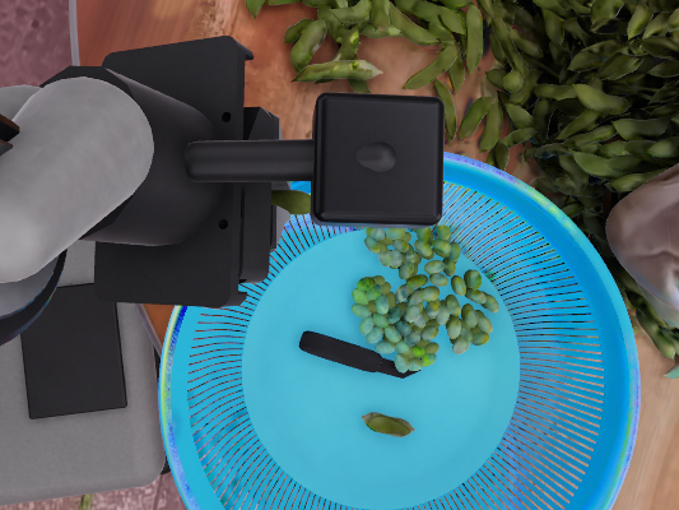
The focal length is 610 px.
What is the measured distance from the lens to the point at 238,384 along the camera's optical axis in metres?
0.439

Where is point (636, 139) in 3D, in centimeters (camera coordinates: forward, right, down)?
(39.6, 18.8, -7.3)

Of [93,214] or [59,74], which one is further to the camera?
[59,74]

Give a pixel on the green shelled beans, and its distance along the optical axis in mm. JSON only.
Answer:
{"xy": [405, 324], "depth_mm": 439}

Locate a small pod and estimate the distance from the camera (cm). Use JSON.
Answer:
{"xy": [344, 55], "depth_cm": 43.5}

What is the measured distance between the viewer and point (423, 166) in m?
0.195

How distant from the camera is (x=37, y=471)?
0.934 metres

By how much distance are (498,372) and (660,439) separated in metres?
0.135

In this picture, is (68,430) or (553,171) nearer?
(553,171)

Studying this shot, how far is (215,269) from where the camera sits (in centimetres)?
22.7

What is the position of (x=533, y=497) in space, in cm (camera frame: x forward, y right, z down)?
(40.5, 12.6, 15.8)

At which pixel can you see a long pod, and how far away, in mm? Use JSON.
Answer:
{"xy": [366, 68], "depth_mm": 430}

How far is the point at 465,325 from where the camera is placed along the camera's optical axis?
0.446 m

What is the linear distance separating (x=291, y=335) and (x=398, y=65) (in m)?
0.214

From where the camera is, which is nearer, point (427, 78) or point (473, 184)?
point (473, 184)

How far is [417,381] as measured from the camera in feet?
1.477

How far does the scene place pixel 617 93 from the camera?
0.411 m

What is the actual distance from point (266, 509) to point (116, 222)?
27.2 centimetres

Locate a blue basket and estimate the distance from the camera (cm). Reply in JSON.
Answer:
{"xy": [277, 376], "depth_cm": 44.0}

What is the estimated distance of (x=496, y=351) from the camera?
45.6 centimetres

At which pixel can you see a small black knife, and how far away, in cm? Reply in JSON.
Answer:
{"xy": [321, 349], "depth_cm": 43.4}

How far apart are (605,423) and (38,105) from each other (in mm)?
361
